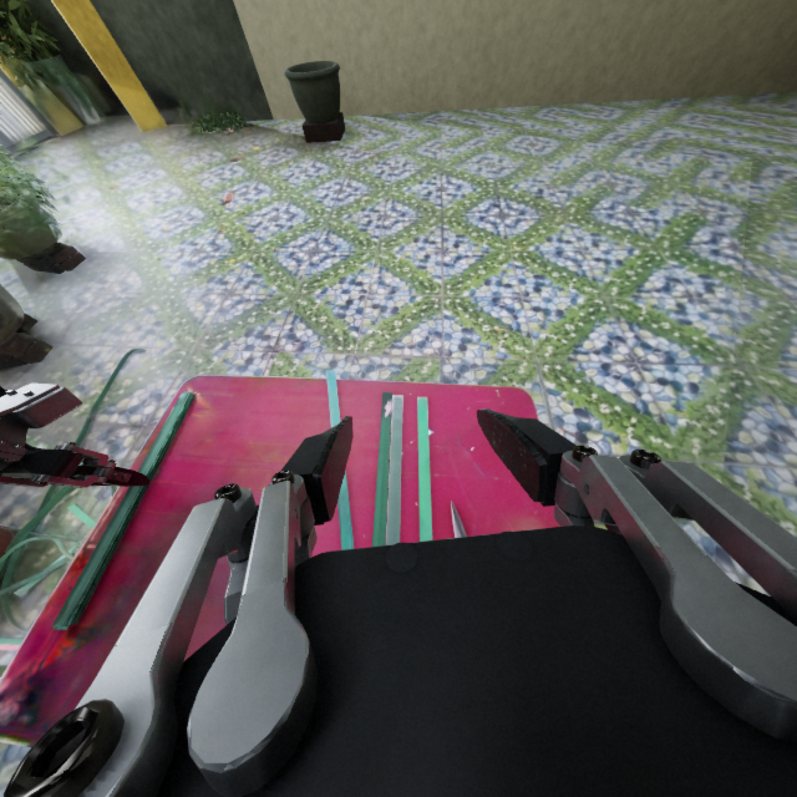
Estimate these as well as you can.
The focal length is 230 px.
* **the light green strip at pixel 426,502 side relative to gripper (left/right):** right
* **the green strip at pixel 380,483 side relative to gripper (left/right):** left
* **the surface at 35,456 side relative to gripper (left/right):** left
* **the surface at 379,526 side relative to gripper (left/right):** left
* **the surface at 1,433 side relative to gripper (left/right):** left
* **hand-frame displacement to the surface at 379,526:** left: 3 centimeters, down: 20 centimeters, forward: 11 centimeters
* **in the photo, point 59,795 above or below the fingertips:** below
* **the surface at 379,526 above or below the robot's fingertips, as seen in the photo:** below
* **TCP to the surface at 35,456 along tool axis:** 8 centimeters
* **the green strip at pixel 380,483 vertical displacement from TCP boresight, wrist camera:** down: 16 centimeters
